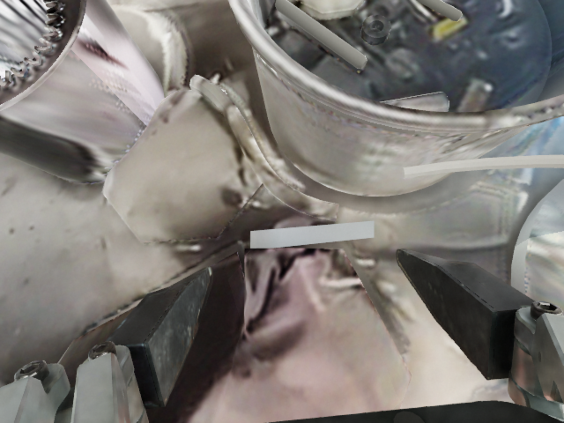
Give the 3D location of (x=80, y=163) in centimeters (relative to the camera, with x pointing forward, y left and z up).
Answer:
(17.5, 12.6, 3.0)

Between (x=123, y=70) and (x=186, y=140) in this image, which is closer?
(x=123, y=70)

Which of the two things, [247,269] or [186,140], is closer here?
[247,269]

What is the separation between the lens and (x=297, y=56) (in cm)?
15.7

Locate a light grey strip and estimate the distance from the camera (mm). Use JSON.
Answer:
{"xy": [257, 237], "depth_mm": 181}

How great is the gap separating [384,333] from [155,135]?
0.19 m

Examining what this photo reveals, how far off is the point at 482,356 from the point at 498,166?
0.05 metres

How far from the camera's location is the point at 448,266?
92mm

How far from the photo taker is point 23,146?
0.15 m

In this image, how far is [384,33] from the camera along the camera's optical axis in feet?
0.50

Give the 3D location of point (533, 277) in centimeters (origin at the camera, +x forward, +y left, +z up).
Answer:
(15.0, -13.4, -3.5)

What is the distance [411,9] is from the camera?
16.1 centimetres

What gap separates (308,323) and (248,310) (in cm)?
3.4

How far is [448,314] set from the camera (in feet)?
0.29

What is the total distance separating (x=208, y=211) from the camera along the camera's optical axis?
0.18 m

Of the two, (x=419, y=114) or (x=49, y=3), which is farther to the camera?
(x=49, y=3)

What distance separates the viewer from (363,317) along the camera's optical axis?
151mm

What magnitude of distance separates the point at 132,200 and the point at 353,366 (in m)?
0.16

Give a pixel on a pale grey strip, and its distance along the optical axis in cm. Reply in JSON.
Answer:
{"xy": [545, 159], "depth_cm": 6.8}
